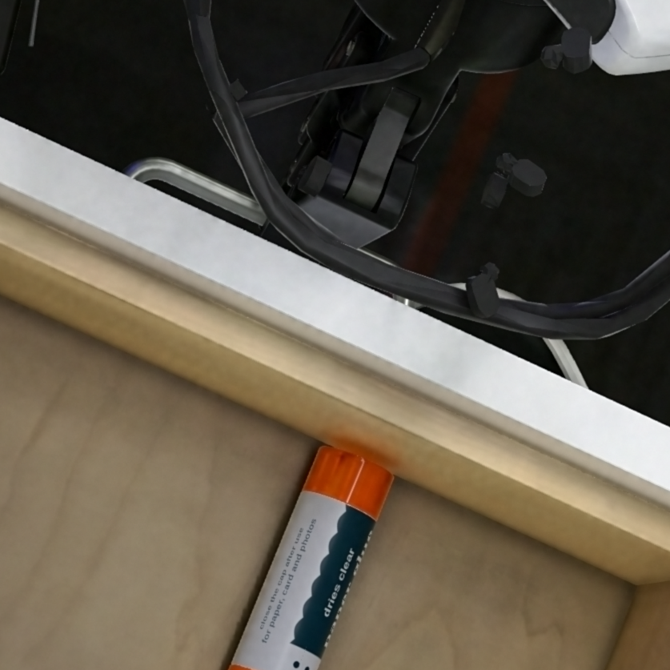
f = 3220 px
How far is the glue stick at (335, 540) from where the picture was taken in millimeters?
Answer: The image puts the glue stick at (335, 540) at a depth of 1058 mm.
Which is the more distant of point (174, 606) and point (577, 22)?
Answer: Of the pair point (174, 606) and point (577, 22), the one farther out is point (174, 606).
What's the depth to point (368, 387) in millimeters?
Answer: The depth of point (368, 387) is 1009 mm.
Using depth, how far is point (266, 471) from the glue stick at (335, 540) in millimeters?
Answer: The straight-line distance between point (266, 471) and the glue stick at (335, 540) is 41 mm.
